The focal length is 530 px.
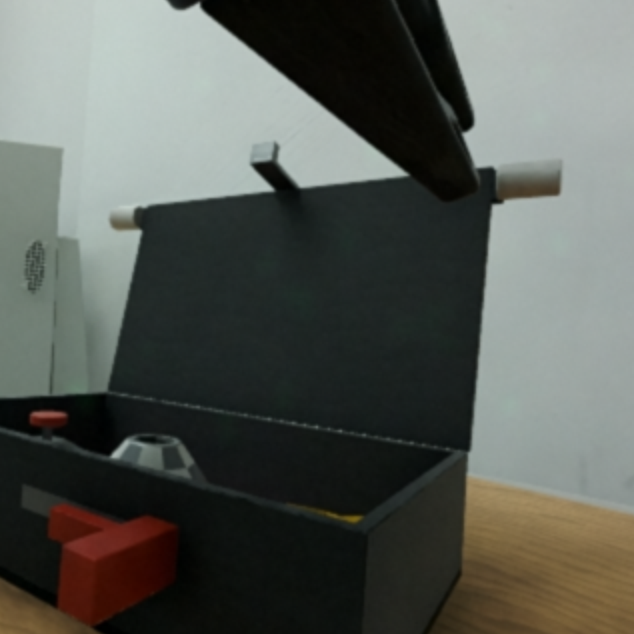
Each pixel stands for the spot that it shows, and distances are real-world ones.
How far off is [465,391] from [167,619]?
10.1 centimetres

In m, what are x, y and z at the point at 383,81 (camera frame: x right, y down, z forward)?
(0.011, -0.045, 0.108)

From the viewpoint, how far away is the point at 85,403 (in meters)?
0.192

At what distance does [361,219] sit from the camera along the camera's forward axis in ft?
0.609

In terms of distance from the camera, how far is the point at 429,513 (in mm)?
113

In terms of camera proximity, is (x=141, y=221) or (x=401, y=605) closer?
(x=401, y=605)

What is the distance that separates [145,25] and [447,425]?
1073 millimetres

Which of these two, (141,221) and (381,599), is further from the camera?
(141,221)

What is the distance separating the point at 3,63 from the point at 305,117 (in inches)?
47.80

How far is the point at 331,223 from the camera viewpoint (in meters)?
0.189

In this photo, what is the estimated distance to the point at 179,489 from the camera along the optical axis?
0.090 metres

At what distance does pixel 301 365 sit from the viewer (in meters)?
0.179

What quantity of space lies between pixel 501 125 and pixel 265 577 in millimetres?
587

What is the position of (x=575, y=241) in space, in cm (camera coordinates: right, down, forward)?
(22.0, -6.8, 54.5)

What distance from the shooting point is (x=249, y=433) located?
0.177 meters

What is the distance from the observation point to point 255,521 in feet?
0.275
